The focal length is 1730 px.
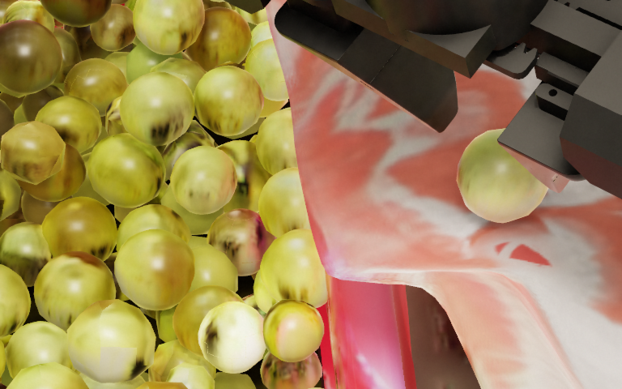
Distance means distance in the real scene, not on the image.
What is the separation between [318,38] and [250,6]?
0.02 m

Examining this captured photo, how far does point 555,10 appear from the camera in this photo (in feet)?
1.59

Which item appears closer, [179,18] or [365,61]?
[365,61]

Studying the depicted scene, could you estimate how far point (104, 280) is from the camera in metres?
0.72

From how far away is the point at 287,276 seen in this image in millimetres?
687

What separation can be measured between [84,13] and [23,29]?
0.092 feet

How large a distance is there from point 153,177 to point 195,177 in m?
0.04

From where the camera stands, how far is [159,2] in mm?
772

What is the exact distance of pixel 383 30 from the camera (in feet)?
1.61

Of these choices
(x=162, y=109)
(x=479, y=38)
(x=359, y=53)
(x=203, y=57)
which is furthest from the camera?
(x=203, y=57)

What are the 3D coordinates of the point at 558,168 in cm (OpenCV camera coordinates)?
(7.0, -0.7, 48.9)

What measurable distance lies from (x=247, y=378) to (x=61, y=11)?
0.19m

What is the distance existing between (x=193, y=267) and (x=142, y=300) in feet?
0.08

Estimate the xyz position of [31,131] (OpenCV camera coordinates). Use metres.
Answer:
(-0.118, -0.027, 0.732)

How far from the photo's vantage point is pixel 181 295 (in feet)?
2.35

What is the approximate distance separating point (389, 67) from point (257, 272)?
0.659ft

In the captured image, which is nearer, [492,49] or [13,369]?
[492,49]

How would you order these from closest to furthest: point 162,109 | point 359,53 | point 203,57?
1. point 359,53
2. point 162,109
3. point 203,57

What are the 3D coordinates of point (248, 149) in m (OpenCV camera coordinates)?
(-0.027, -0.020, 0.756)

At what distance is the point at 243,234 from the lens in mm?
726

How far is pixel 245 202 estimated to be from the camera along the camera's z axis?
29.69 inches

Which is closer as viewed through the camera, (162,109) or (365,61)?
(365,61)

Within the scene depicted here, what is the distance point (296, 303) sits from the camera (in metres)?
0.69
